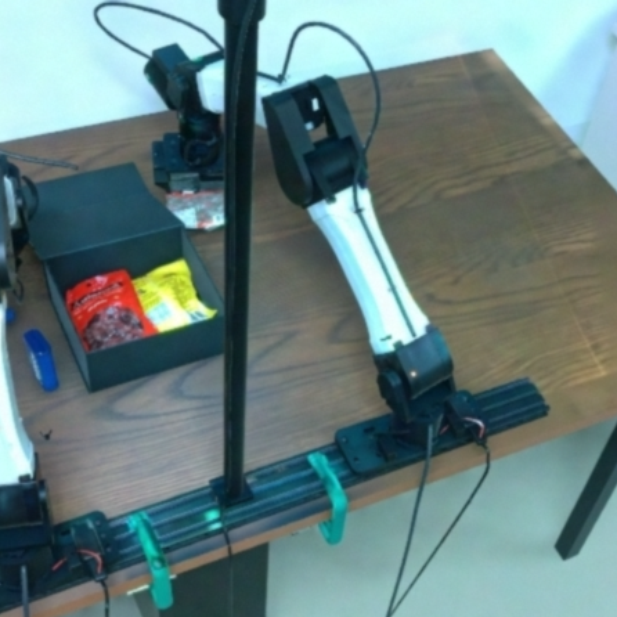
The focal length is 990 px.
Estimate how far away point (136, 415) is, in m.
1.29
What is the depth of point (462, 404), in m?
1.31
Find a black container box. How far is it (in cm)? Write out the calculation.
Location: (74, 222)
Edge pixels: (48, 296), (193, 246)
Span in the image = √((193 − 48)² + (296 − 246)²) = 153 px
Physical span ≈ 20.8 cm
Distance = focal length × physical span ÷ span in the image = 990 × 20.8 ÷ 153 = 134.6 cm
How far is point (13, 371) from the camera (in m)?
1.31
